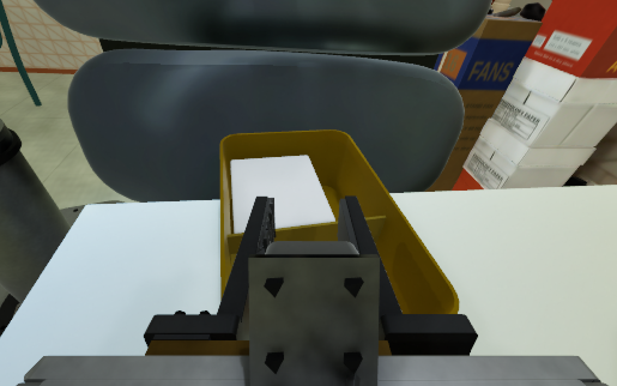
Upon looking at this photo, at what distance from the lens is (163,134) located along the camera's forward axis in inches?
21.38

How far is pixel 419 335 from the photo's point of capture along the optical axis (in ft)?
0.277

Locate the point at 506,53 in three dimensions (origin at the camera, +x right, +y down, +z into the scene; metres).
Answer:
(0.705, -0.500, 0.982)

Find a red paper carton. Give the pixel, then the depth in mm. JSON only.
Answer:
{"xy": [573, 31], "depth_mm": 847}

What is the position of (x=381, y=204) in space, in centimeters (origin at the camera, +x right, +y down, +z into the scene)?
(6.3, 0.9, 24.3)

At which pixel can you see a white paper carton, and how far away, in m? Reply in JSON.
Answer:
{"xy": [575, 113], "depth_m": 0.931}

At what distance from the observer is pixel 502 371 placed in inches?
2.86

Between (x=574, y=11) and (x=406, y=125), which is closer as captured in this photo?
(x=406, y=125)

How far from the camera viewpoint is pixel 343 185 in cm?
32.7

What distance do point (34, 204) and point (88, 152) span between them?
6.15 inches

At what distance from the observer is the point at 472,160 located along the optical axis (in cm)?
126.4

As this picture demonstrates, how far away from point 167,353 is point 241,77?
0.492 metres

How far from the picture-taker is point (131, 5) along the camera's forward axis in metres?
0.402

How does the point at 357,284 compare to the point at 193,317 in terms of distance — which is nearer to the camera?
the point at 357,284

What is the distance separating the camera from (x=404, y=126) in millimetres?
585

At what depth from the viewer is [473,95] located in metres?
1.078

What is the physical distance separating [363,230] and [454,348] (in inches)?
2.19

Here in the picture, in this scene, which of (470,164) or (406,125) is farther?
(470,164)

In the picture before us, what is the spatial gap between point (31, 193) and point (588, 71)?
4.555 feet
